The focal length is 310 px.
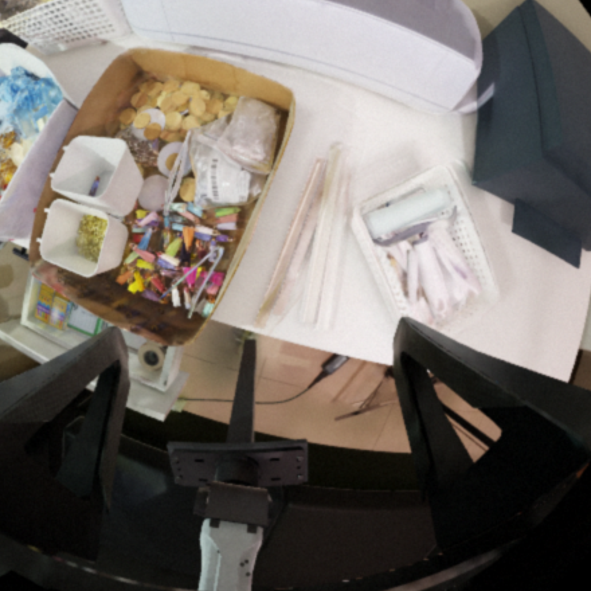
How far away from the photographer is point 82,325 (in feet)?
2.155

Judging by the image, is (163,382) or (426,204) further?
(163,382)

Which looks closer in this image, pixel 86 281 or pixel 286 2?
pixel 286 2

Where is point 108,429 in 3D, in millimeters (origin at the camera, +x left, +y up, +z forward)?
(56, -44, 77)

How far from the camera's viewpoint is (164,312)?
36.7cm

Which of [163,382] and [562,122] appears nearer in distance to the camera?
[562,122]

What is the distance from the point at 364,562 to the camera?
891mm

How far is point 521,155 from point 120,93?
22.17 inches

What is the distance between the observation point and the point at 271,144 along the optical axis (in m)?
0.336

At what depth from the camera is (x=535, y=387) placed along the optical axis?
0.168 ft

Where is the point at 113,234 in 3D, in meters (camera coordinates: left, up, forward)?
(0.214, 0.067, 0.312)

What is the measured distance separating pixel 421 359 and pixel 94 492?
107 millimetres

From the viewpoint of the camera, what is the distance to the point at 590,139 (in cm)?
24.5

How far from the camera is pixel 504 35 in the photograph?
0.305 m

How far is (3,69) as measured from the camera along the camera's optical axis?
26.2 centimetres

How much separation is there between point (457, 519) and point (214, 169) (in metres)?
0.379

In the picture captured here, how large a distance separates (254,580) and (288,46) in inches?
62.09
